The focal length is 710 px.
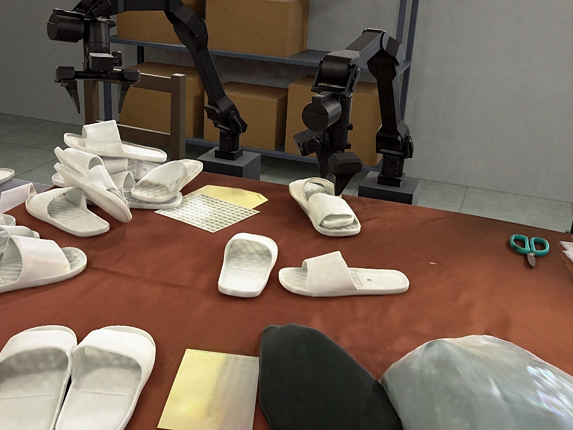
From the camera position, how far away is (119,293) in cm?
120.4

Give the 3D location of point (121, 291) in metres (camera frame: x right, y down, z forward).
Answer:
(-0.282, 0.131, 1.211)

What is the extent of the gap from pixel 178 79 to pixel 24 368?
1.579 metres

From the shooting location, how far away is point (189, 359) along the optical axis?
3.372 ft

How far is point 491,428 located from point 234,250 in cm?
71.2

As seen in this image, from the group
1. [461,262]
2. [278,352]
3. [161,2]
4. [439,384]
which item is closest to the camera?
[439,384]

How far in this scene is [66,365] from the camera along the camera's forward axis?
980 millimetres

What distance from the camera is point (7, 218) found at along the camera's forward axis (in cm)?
144.0

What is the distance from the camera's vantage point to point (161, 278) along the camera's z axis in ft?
4.157

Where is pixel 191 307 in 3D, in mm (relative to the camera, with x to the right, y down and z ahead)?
(-157, 153, 1174)

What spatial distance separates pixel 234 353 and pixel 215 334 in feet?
0.199

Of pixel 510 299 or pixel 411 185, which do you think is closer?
pixel 510 299

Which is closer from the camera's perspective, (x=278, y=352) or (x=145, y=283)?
(x=278, y=352)

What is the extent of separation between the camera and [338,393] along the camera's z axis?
2.887 feet

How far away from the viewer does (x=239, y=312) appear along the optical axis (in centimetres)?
117.1

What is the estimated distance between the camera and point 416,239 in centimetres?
150.3

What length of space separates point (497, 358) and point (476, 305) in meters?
0.344
